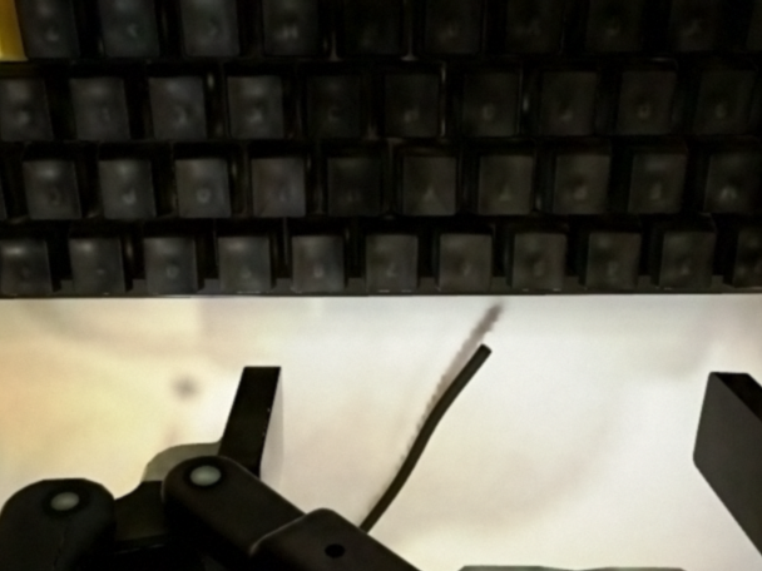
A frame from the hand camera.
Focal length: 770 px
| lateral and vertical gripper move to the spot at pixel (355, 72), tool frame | left 0.028 m, up 0.062 m |
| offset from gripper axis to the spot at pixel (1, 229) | left 0.120 m, up 0.023 m |
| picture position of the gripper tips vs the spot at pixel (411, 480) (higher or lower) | higher |
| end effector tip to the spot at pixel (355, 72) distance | 0.081 m |
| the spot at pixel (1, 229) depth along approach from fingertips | 0.045 m |
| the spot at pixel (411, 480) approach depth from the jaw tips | 0.077 m |
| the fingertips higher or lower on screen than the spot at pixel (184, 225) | lower |
